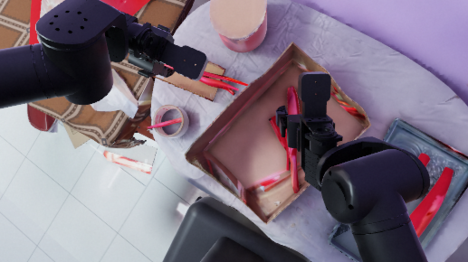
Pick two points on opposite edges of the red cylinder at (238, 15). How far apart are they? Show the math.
True size ≈ 13.1 cm
Endpoints: (210, 15), (267, 15)
Size in pixels = 267 − 210 = 57 px
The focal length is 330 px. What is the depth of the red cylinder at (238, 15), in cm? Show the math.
Distance = focal length × true size / size in pixels = 330 × 13.1 / 57 = 75.8 cm
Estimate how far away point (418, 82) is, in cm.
74.8
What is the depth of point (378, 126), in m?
0.761
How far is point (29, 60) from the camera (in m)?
0.408
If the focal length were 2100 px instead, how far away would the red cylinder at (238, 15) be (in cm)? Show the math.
Distance = focal length × true size / size in pixels = 2100 × 13.1 / 57 = 482.6 cm
